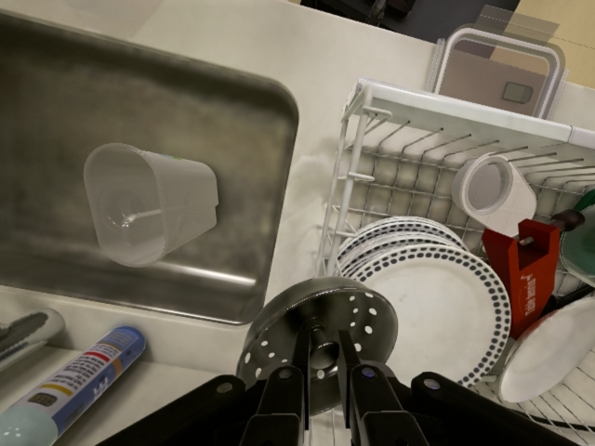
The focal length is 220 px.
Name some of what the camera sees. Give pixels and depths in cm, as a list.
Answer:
- white wire dish rack (583, 143): 18.1 cm
- white plastic container (487, 196): 31.7 cm
- sink faucet (15, 345): 36.8 cm
- translucent plastic container (156, 223): 42.2 cm
- bottle (69, 385): 31.6 cm
- white plate (588, 321): 32.6 cm

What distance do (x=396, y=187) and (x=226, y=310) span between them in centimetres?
39.7

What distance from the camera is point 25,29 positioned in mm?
368

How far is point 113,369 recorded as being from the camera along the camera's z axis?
1.190ft

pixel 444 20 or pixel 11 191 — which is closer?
pixel 444 20

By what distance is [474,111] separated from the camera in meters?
0.184

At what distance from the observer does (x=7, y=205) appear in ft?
1.823

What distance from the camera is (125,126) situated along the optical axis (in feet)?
1.633

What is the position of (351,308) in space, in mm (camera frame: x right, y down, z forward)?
(34, 50, 124)

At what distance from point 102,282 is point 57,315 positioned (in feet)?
0.245

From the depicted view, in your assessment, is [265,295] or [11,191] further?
[11,191]

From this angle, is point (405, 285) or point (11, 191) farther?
point (11, 191)

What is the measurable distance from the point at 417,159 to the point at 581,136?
0.544 ft

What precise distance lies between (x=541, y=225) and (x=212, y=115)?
0.606m

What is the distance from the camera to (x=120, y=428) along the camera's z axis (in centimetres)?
33.5

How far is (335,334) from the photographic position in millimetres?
128

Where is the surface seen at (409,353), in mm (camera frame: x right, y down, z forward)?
(176, 200, 315)

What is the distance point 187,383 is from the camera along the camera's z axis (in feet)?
1.340
